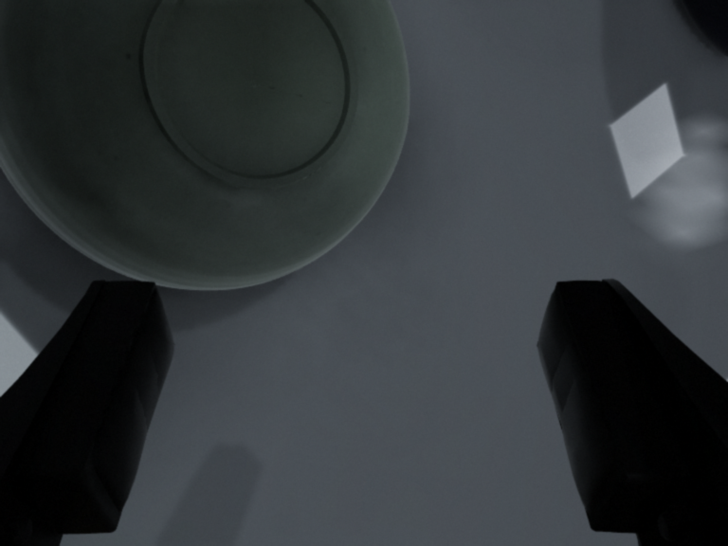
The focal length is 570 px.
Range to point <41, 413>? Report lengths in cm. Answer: 9.1 cm
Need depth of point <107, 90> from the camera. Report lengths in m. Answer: 0.128 m
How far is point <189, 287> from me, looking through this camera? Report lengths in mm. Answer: 177 mm
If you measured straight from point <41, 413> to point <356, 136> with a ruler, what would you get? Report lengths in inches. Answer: 4.0 in
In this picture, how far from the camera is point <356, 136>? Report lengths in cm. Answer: 15.7 cm
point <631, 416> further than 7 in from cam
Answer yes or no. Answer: no
